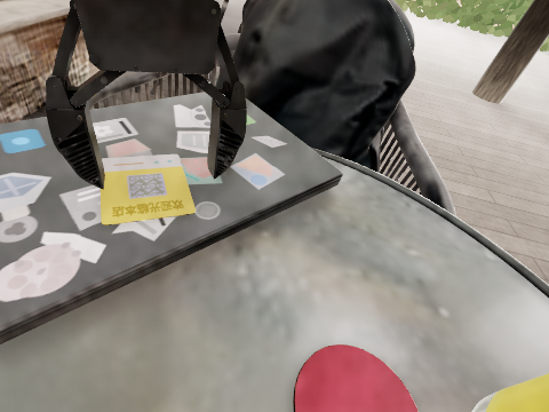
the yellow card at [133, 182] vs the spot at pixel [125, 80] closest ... yellow card at [133, 182]
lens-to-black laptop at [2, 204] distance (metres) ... 0.224
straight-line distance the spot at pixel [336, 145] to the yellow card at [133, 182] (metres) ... 0.374
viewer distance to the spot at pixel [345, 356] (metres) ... 0.229
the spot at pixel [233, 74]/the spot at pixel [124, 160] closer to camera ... spot at pixel [233, 74]
